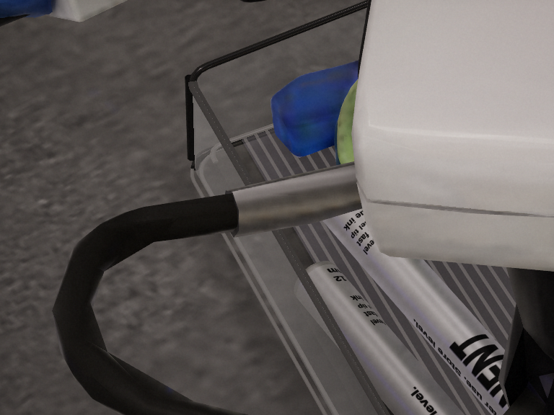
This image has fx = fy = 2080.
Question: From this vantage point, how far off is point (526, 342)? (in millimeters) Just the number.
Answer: 323

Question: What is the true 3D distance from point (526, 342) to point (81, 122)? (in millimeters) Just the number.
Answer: 278

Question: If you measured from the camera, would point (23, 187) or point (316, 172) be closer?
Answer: point (316, 172)

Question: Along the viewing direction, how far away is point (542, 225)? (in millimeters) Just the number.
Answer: 222

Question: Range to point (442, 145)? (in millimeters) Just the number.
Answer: 222

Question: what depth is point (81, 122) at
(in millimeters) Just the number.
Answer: 581

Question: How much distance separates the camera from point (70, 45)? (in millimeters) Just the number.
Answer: 601

